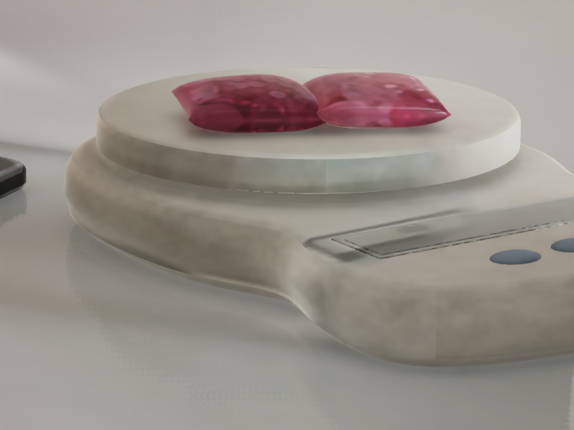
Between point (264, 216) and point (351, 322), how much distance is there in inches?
2.61

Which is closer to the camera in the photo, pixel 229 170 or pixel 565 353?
pixel 565 353

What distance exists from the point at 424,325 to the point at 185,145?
12.2cm

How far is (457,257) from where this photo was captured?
59.9 cm

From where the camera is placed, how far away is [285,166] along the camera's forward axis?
0.648 metres

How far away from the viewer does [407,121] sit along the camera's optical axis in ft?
2.228

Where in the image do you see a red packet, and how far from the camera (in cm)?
(291,101), 67.7 cm

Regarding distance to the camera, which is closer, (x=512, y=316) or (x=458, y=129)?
(x=512, y=316)

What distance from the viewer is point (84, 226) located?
2.279 feet

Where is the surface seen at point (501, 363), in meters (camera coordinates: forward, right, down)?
(0.584, 0.058, 0.040)

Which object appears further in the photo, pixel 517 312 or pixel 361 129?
pixel 361 129

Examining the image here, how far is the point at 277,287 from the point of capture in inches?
24.78

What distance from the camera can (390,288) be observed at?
57.5 centimetres

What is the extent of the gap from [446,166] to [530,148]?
0.229ft

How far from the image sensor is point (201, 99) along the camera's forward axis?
67.6 cm

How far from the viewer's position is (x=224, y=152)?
0.654m

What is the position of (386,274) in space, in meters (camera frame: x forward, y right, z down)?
(0.583, 0.027, 0.016)

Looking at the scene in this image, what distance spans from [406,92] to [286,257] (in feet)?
0.294
